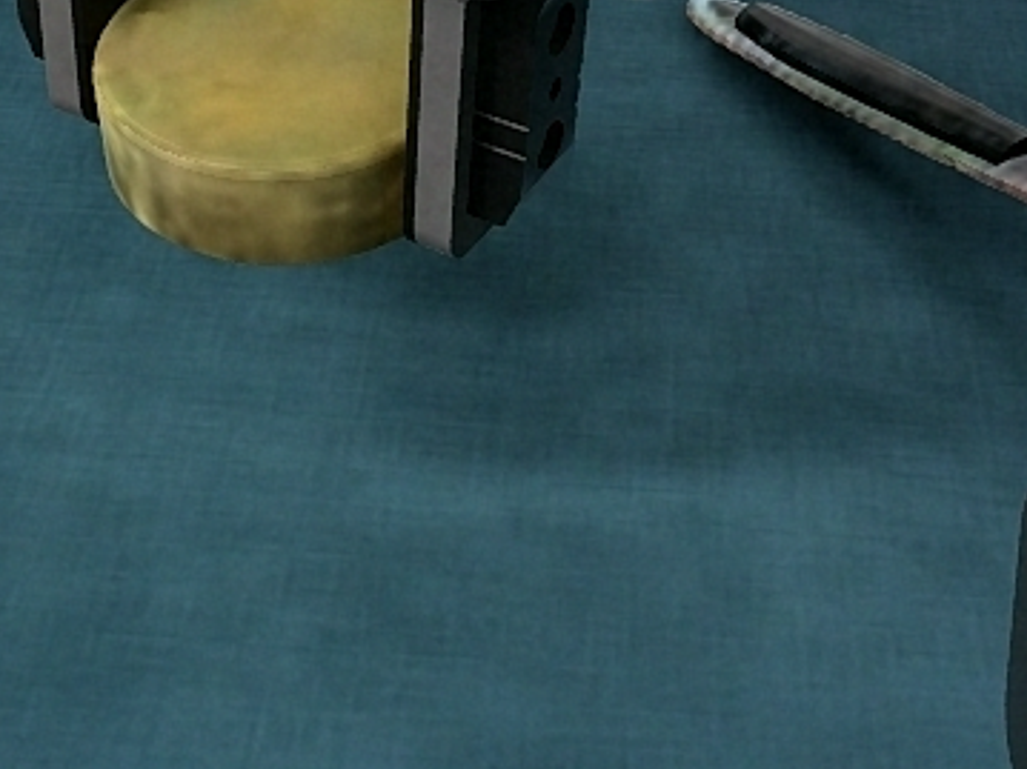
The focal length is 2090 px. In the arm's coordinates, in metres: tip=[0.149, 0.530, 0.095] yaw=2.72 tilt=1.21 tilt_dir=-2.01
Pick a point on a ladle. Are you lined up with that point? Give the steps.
Ladle: pixel (1014, 147)
Going straight down, the gripper lands: below the image
Offset right in the image ≈ 0.093 m
Offset up in the image ≈ 0.179 m
Image right, in the arm's axes = (cos(yaw), sin(yaw)) = (cos(2.72), sin(2.72)) = (-0.912, 0.409)
Image up, in the arm's axes = (-sin(yaw), cos(yaw)) = (-0.409, -0.912)
Move = offset right * image right + offset up * image up = 0.093 * (-0.912, 0.409) + 0.179 * (-0.409, -0.912) = (-0.158, -0.125) m
Goal = tip + move = (0.149, 0.530) + (-0.158, -0.125) = (-0.009, 0.405) m
Length of the move = sqrt((-0.158)^2 + (-0.125)^2) = 0.201 m
Lined up (within 0.02 m)? 0.201 >= 0.02, so no
